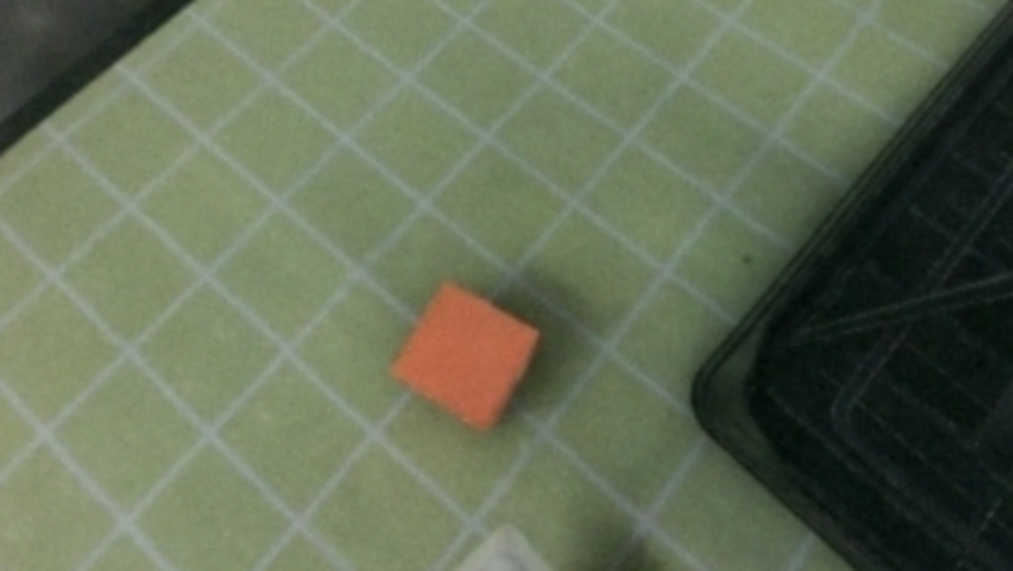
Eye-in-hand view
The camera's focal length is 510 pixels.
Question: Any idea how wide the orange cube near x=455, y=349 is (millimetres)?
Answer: approx. 36 millimetres

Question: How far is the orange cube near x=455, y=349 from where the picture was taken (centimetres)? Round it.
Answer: approx. 16 centimetres

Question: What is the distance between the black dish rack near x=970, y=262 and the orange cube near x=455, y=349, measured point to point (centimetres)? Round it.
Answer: approx. 19 centimetres

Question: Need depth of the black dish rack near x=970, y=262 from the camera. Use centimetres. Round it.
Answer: approx. 19 centimetres

